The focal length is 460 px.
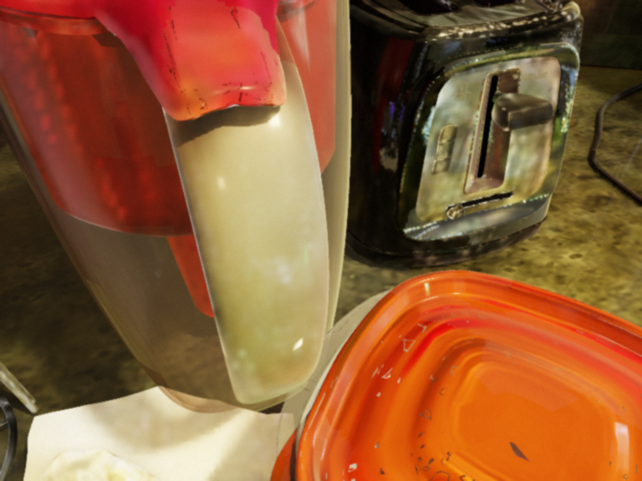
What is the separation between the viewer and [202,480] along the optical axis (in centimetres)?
25.6

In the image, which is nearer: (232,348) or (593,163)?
(232,348)

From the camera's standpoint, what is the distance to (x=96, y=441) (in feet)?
0.830

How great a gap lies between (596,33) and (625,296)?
51.0cm

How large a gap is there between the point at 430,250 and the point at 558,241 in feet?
0.433

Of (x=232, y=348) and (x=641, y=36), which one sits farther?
(x=641, y=36)

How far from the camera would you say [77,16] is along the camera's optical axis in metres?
0.110

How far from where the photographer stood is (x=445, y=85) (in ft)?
0.972

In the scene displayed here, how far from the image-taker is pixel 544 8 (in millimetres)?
318

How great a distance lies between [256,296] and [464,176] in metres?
0.268

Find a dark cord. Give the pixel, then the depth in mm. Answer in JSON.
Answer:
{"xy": [634, 194], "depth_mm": 454}

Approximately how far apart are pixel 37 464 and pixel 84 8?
0.231 m

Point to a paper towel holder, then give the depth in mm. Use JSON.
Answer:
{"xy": [13, 440], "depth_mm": 269}

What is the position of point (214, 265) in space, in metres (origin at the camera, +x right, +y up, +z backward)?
(-0.024, -0.006, -0.107)

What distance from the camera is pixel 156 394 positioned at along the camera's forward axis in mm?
281

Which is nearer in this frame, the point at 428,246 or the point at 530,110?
the point at 530,110

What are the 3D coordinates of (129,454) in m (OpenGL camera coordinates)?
(-0.107, -0.120, -0.260)

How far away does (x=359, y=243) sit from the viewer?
38.3 cm

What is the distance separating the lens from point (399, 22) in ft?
0.971
